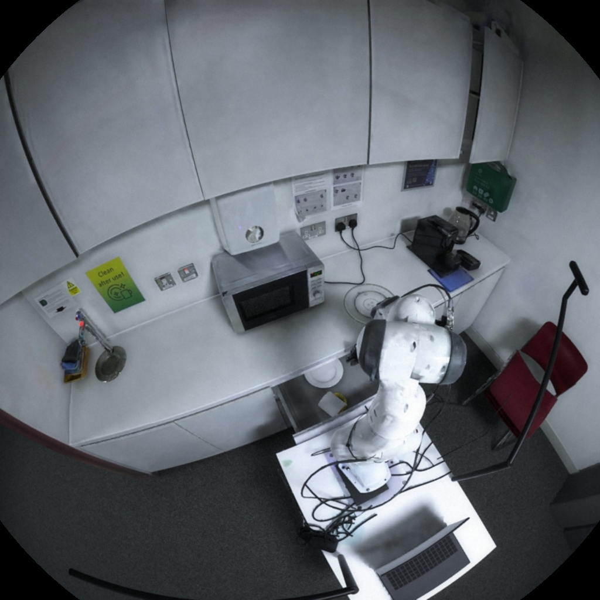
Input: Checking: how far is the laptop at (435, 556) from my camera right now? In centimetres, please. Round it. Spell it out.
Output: Fifty-one centimetres
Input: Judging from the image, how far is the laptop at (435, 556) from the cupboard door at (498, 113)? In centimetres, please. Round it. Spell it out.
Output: Two hundred one centimetres
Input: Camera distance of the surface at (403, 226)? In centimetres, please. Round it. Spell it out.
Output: One hundred fifty-eight centimetres
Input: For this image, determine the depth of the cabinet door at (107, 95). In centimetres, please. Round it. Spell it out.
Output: Thirty-six centimetres
